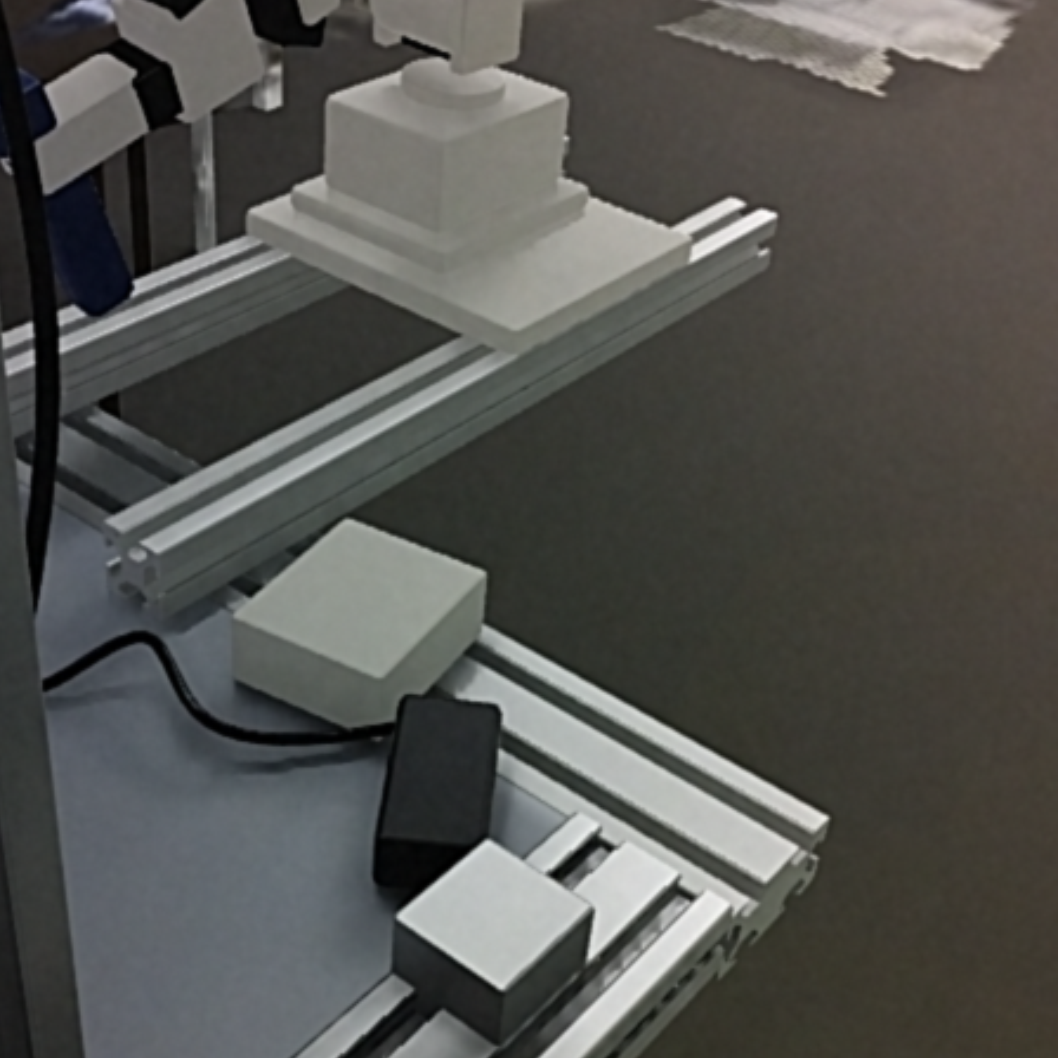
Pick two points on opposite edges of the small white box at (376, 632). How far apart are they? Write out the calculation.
Actual size ≈ 6.9 cm
Opposite edges: (266, 585), (450, 664)
Apparent size = √((450 − 266)² + (664 − 585)²) = 200 px
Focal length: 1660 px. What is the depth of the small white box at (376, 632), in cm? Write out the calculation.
Depth = focal length × actual size / apparent size = 1660 × 6.9 / 200 = 57.3 cm
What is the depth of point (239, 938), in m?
0.481
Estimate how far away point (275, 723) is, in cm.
55.5
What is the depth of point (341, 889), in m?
0.499
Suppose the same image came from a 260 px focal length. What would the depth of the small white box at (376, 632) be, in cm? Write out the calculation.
Depth = focal length × actual size / apparent size = 260 × 6.9 / 200 = 9.0 cm
